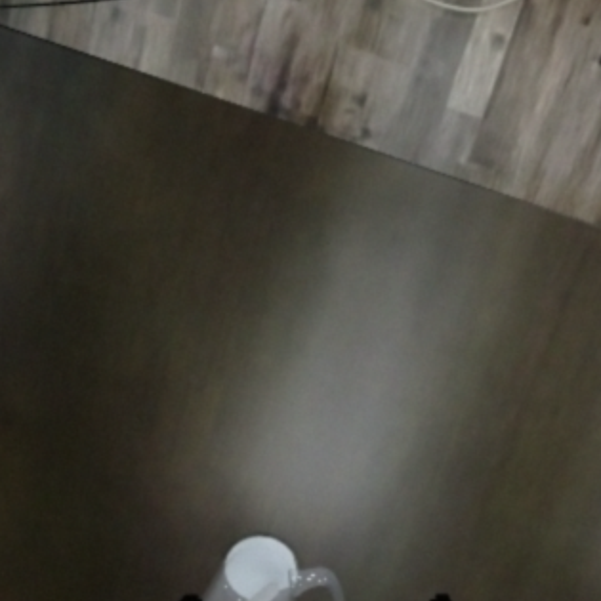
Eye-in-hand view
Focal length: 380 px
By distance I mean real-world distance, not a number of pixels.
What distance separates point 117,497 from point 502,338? 34 cm
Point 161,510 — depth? 34 cm
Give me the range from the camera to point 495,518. 29 cm
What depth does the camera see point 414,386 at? 29 cm
